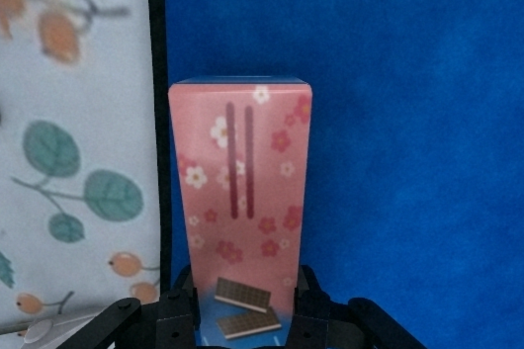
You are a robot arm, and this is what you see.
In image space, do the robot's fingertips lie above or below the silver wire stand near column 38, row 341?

above

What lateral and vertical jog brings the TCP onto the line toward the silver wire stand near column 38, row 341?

144 mm left; 59 mm down

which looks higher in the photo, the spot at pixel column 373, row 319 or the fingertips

the fingertips

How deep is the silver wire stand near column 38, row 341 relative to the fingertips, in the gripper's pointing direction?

16 mm

